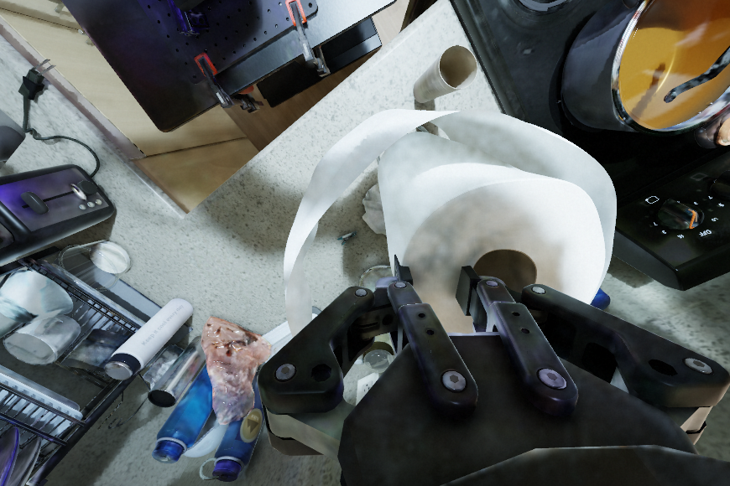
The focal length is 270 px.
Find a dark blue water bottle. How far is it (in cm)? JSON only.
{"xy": [237, 458], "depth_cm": 70.1}
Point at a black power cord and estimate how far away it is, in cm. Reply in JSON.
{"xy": [33, 82], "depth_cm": 55.0}
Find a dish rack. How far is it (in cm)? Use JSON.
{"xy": [49, 461], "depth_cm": 50.5}
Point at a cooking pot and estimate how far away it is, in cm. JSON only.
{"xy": [602, 32], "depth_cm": 41.4}
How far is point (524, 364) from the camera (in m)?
0.074
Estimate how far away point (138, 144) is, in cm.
73.1
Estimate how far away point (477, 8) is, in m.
0.472
